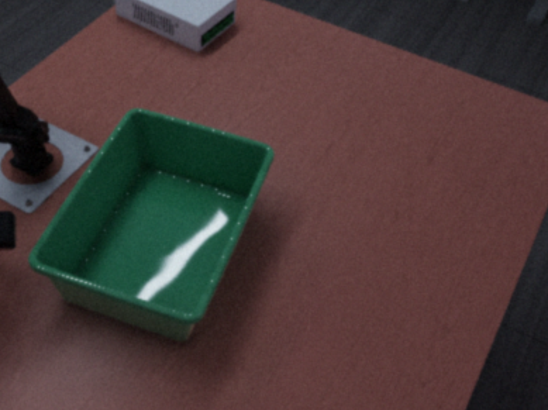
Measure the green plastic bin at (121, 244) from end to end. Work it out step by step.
Physical size: about 30.1 cm
Edges: (77, 182), (233, 252)
Size in pixels = sqrt((233 - 77)^2 + (252 - 182)^2) = 171 px
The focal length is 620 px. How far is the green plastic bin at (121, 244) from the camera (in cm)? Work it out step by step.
Distance = focal length * physical size / size in pixels = 620 * 30.1 / 171 = 109.1 cm
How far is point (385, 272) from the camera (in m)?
1.135
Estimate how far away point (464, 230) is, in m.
1.198
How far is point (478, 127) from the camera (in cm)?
137.1
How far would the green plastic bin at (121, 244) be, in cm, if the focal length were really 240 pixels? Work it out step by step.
Distance = focal length * physical size / size in pixels = 240 * 30.1 / 171 = 42.2 cm
